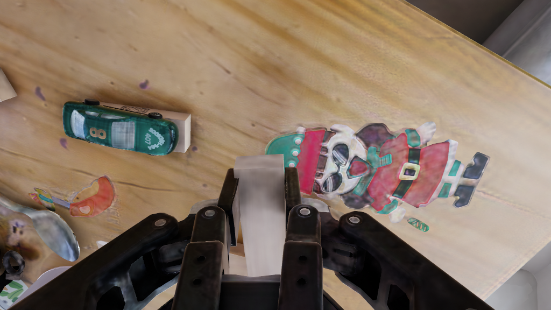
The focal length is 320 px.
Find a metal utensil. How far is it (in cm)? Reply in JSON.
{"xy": [50, 220], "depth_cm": 27.4}
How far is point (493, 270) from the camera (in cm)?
28.8
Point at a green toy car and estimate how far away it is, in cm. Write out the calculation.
Location: (110, 120)
Endpoints: (62, 114), (179, 139)
Apparent span = √((179 - 62)² + (139 - 114)²) = 120 px
Physical span ≈ 7.4 cm
Distance from the camera = focal length × physical span / apparent span = 320 × 7.4 / 120 = 19.7 cm
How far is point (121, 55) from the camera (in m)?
0.214
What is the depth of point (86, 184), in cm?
25.9
